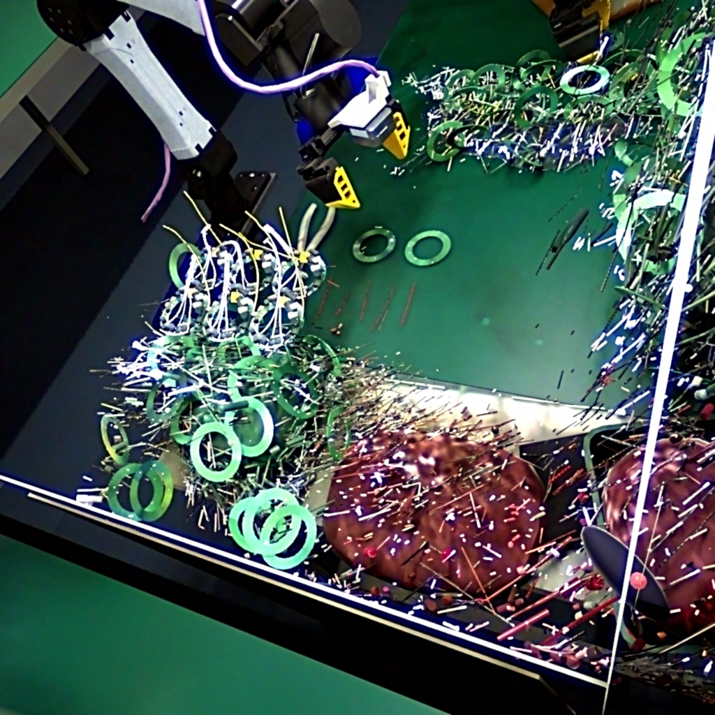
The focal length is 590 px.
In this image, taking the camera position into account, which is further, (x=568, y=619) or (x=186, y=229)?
(x=186, y=229)

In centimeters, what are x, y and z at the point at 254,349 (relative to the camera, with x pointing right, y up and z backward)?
(-12.4, 1.0, -71.3)

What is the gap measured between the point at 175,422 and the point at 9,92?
1607 mm

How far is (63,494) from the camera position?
180.6cm

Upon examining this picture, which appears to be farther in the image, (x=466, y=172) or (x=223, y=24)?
(x=466, y=172)

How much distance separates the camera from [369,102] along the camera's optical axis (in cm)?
67.2

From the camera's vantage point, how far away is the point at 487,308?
0.772 meters

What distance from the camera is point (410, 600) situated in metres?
1.135

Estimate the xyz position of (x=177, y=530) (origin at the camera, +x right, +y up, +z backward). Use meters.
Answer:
(-0.490, -0.469, -1.610)

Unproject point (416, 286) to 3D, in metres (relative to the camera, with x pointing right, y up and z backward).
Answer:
(0.083, 0.099, -0.831)

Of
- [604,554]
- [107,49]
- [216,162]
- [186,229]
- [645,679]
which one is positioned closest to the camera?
[604,554]

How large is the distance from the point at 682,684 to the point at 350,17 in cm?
66.5

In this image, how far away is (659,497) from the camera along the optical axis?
1.399 ft

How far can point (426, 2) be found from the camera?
126.1 centimetres

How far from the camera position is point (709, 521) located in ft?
1.355

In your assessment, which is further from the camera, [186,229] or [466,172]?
[186,229]

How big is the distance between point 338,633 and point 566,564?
2.938 ft

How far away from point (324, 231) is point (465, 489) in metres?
0.498

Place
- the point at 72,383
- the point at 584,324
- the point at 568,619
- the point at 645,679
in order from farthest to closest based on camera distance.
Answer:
the point at 72,383
the point at 568,619
the point at 584,324
the point at 645,679

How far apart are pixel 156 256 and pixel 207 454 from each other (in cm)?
182.7

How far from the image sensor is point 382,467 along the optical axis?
66.2 cm

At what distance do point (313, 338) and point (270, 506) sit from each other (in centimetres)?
22.1

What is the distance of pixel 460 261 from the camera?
0.831m
